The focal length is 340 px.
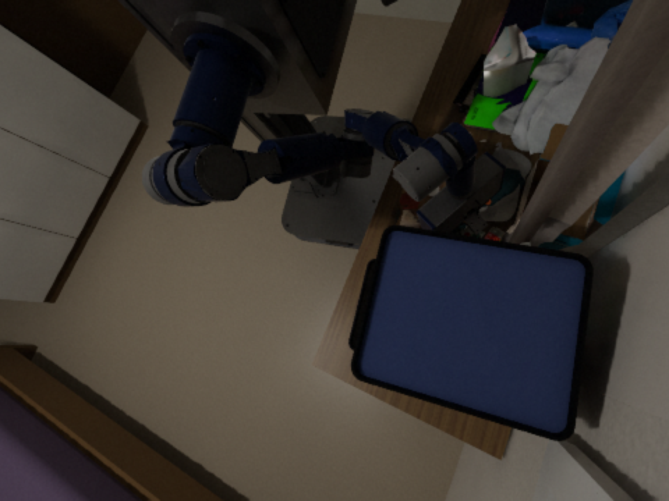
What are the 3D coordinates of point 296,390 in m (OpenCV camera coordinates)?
(-0.161, 0.624, 1.539)

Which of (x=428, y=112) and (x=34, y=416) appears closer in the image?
(x=428, y=112)

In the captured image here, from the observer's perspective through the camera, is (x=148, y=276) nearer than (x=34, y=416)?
No

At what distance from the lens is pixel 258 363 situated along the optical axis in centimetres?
163.4

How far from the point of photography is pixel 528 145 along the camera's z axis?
674mm

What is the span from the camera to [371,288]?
1.224 feet

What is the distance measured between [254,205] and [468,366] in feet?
5.491

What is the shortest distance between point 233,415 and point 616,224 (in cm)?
167.1

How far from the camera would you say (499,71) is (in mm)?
654

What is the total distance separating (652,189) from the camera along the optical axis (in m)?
0.284

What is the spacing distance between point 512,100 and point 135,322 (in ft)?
6.647

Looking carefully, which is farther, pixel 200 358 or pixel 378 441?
pixel 200 358

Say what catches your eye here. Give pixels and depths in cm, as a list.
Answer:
- black crate (549, 434): 28.5 cm
- green spiral notebook (478, 113): 73.9 cm
- glossy white packaging (519, 61): 64.4 cm
- beige curtain (626, 96): 18.4 cm

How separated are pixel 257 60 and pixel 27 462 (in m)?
1.623

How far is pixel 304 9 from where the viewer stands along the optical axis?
0.542 m

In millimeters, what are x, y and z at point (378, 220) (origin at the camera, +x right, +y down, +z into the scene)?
(107, -70, 793)

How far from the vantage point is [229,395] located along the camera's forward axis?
5.401 ft

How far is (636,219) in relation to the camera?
1.129 feet
